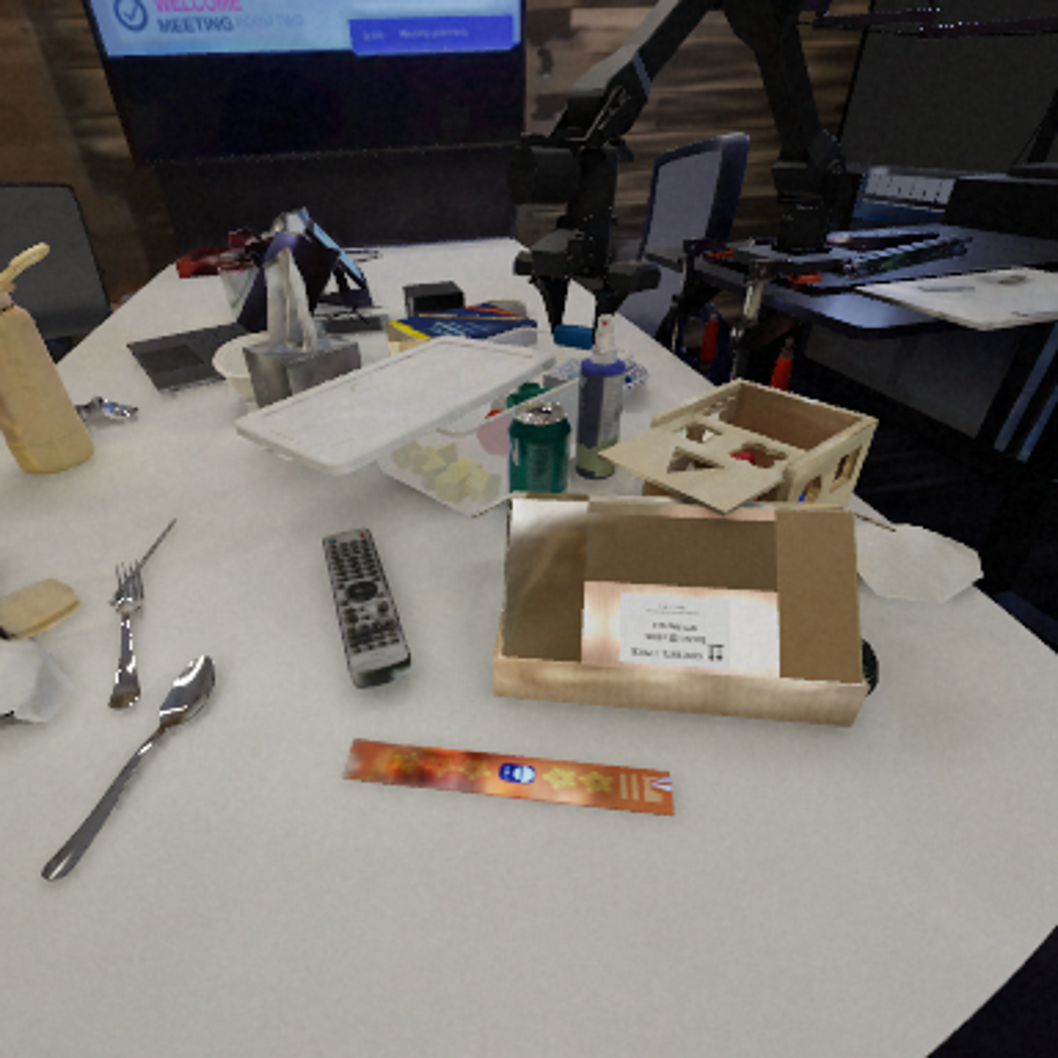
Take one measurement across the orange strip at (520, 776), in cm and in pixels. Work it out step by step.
True span ≈ 22.0 cm
Opposite edges: (347, 757), (671, 794)
Span in the image = √((671 − 347)² + (794 − 757)²) = 326 px
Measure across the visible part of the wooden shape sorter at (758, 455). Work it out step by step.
True span ≈ 19.5 cm
Opposite edges: (650, 425), (856, 482)
Span in the image = √((856 − 650)² + (482 − 425)²) = 214 px
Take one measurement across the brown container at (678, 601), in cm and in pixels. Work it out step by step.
True span ≈ 25.0 cm
Opposite edges: (501, 586), (859, 617)
Span in the image = √((859 − 501)² + (617 − 586)²) = 359 px
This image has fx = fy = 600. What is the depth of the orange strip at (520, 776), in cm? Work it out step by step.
Distance = focal length × true span / span in the image = 600 × 22.0 / 326 = 40.5 cm
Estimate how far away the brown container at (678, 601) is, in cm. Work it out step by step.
Distance = focal length × true span / span in the image = 600 × 25.0 / 359 = 41.8 cm
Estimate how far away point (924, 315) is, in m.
0.746
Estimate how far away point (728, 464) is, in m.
0.486
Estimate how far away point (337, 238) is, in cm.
212.3
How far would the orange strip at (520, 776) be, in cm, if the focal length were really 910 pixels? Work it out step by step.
Distance = focal length × true span / span in the image = 910 × 22.0 / 326 = 61.4 cm
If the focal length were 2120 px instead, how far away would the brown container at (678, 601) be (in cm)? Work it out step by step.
Distance = focal length × true span / span in the image = 2120 × 25.0 / 359 = 147.6 cm
